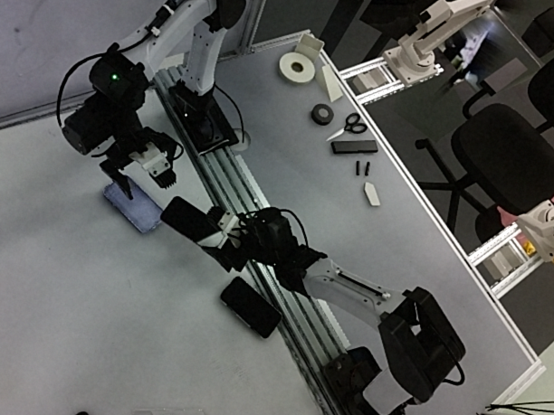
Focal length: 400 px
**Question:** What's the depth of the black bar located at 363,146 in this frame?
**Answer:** Looks like 117.1 centimeters.

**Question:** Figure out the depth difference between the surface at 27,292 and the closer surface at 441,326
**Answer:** 23.2 centimeters more distance.

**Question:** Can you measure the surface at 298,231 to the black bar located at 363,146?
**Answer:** My estimate is 34.3 centimeters.

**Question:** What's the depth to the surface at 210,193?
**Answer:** It's roughly 102.8 centimeters from the lens.

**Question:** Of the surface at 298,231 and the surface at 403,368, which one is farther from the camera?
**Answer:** I think the surface at 298,231.

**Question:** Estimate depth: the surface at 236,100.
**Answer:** Depth: 112.0 centimeters.

